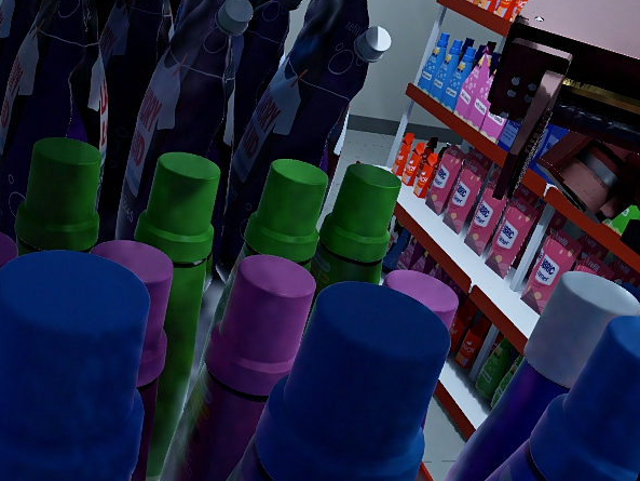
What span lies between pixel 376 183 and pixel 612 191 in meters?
0.615

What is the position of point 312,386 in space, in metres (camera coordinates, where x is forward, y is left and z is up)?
(0.165, 0.002, -0.030)

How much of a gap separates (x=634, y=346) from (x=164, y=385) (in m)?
0.232

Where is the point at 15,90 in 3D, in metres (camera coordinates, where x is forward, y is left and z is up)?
(0.471, 0.187, 0.092)

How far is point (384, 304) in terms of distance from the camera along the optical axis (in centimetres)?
17.4

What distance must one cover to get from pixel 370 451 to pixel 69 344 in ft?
0.221

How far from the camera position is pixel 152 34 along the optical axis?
58.9cm

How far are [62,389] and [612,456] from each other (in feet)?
0.419

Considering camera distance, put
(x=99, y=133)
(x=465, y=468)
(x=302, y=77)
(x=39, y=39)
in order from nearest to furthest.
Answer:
(x=465, y=468), (x=39, y=39), (x=99, y=133), (x=302, y=77)

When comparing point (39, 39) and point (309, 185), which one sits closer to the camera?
point (309, 185)

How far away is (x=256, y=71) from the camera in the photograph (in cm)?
63.2

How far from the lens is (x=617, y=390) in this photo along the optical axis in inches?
7.43

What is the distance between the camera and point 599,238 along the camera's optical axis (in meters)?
2.036

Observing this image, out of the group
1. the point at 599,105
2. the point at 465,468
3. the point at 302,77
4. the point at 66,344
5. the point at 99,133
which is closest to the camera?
the point at 66,344

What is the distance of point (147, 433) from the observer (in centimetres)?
27.6

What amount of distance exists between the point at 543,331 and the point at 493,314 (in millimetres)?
1977

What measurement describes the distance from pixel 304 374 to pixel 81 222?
0.193m

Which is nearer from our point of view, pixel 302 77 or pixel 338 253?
pixel 338 253

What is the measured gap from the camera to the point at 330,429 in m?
0.165

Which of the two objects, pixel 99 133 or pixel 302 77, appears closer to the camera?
pixel 99 133

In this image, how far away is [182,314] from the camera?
1.172 feet

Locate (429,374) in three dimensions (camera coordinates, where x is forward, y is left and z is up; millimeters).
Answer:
(162, -22, -27)

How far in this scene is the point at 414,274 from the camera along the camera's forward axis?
0.310 meters
